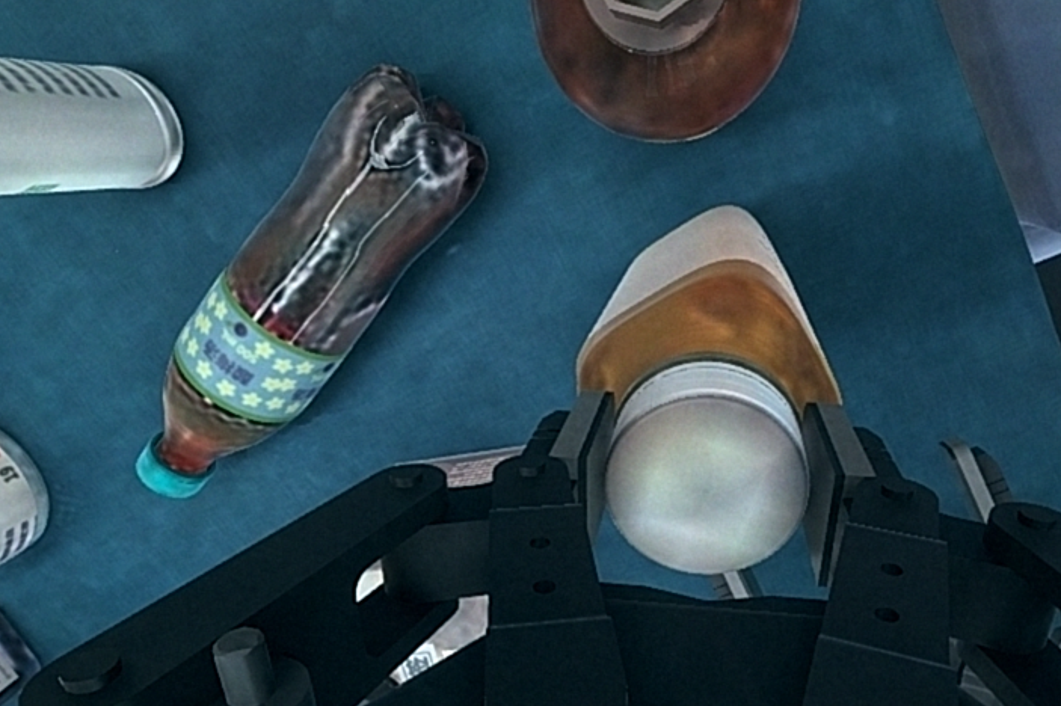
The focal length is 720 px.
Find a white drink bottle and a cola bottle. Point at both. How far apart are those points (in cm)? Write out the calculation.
White drink bottle: pixel (62, 115), depth: about 27.0 cm
Cola bottle: pixel (375, 225), depth: about 28.4 cm
Gap across the image: about 11.9 cm
Depth gap = 28.4 - 27.0 = 1.4 cm
Straight-line distance = sqrt(gap across the image^2 + depth gap^2) = sqrt(11.9^2 + 1.4^2) = 12.0 cm
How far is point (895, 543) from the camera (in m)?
0.087
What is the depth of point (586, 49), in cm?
16.0
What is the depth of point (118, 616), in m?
0.460
